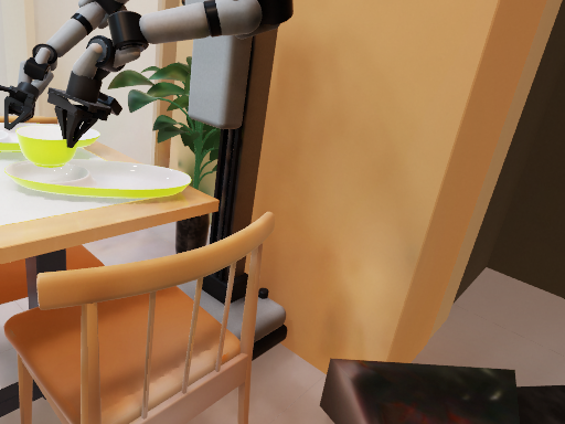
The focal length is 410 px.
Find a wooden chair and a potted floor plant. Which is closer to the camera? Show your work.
Wooden chair: pixel (99, 331), depth ≈ 90.7 cm
Potted floor plant: pixel (196, 139), depth ≈ 188.7 cm
Comparison: 90.7 < 188.7
Closer: wooden chair
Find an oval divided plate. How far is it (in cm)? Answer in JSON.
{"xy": [159, 183], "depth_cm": 98.4}
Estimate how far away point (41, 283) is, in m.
0.56
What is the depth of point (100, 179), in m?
0.95
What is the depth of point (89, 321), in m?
0.61
